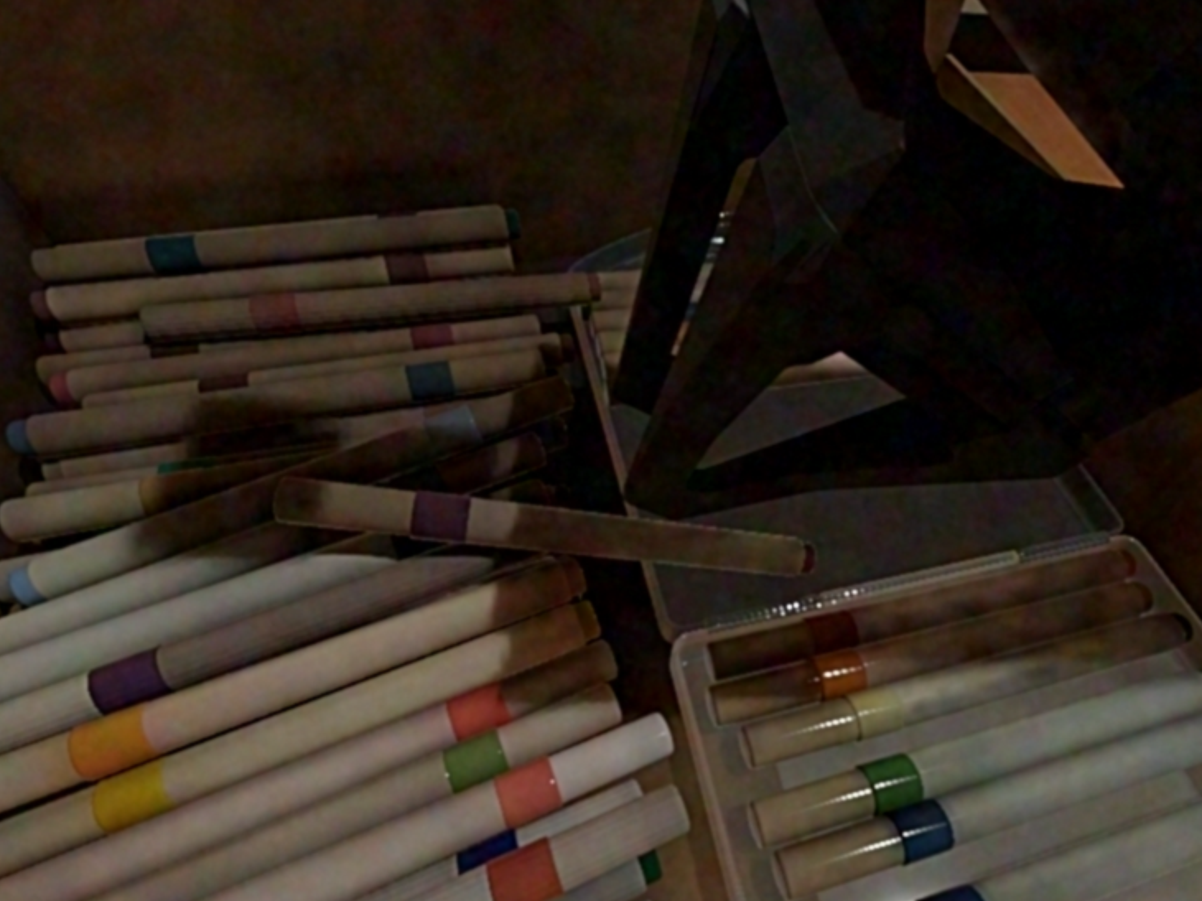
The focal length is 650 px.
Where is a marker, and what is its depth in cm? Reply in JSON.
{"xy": [470, 518], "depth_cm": 14.5}
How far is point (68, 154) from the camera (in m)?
0.18
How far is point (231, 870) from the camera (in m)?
0.12
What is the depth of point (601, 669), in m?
0.15
